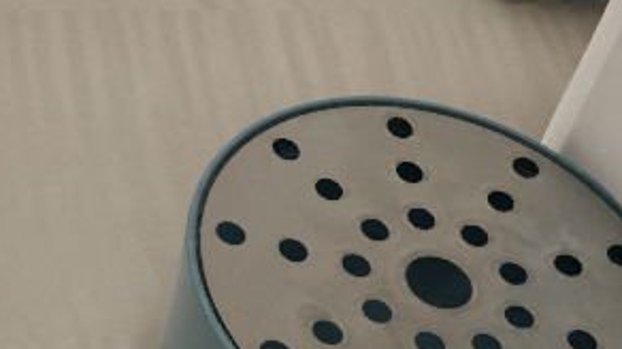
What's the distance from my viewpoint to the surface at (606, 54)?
31.1 centimetres.
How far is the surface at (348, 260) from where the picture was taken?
34.8 centimetres.
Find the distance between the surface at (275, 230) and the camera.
28.5 centimetres.
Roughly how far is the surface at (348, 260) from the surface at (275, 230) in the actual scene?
6.7 centimetres.
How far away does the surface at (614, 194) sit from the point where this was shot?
31.7 centimetres.
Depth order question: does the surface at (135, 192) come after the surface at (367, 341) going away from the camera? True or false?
True.
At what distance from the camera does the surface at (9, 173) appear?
34.4 centimetres.
